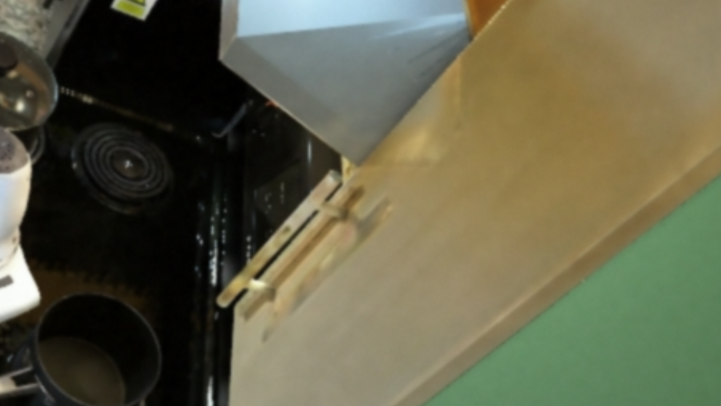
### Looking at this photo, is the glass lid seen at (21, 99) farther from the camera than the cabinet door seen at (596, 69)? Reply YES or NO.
YES

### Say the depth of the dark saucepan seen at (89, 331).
1.51 m

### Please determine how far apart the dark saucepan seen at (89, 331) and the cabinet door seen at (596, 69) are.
1.05 m

